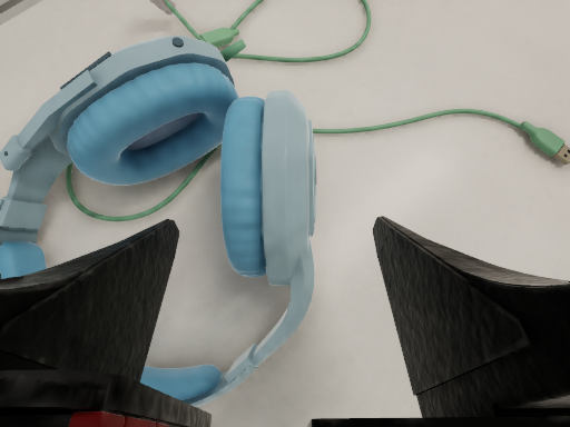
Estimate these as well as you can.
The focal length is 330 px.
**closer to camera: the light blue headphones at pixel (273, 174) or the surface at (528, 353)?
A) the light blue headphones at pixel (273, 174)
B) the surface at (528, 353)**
B)

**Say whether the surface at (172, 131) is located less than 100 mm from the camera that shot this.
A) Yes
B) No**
B)

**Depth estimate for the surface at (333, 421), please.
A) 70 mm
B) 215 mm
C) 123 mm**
A)

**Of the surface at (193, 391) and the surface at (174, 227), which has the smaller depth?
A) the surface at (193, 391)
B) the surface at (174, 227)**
B)

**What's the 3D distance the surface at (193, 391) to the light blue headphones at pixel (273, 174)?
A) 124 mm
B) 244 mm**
A)

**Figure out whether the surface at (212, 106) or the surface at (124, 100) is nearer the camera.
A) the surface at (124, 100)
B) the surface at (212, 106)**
A)

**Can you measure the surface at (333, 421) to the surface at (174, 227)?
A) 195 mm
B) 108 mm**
B)

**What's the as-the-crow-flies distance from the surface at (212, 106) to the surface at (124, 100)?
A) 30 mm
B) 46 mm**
B)

